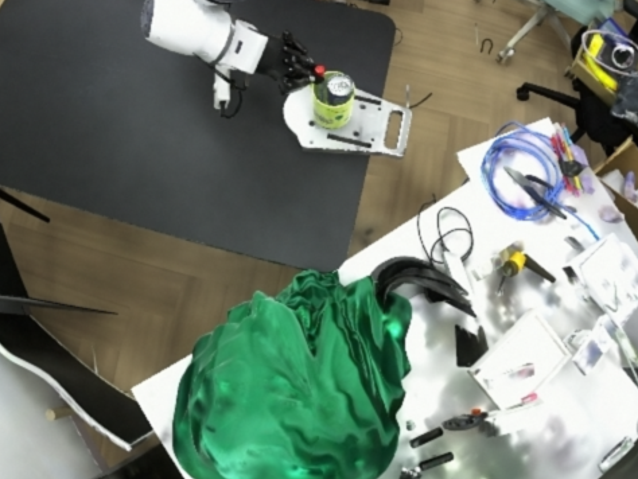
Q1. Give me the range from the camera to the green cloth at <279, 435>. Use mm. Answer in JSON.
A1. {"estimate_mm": 623}

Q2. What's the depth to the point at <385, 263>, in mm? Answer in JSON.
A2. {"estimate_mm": 916}

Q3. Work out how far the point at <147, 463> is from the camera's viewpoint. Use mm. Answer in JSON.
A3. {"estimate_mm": 1258}

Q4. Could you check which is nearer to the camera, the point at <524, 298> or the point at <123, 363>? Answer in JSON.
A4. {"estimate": "point at <524, 298>"}

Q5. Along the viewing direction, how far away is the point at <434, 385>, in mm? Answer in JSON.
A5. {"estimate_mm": 865}

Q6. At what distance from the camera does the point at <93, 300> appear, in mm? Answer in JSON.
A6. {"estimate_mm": 1613}

